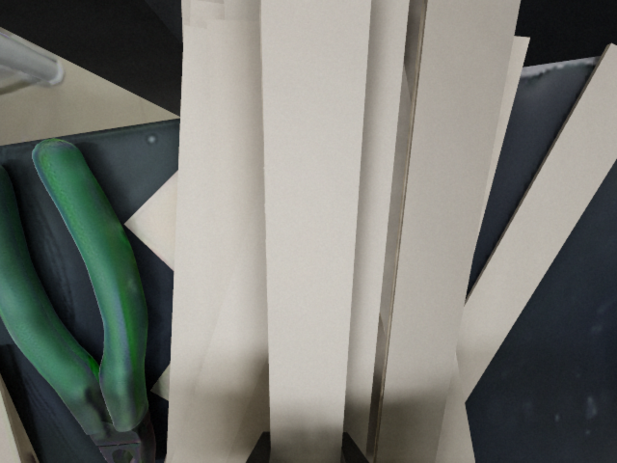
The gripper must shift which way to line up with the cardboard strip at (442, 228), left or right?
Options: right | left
right
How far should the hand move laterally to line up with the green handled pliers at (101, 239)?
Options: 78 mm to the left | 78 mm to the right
78 mm to the left
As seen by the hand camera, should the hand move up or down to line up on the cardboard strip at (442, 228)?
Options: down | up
up
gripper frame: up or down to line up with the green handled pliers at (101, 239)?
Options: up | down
up
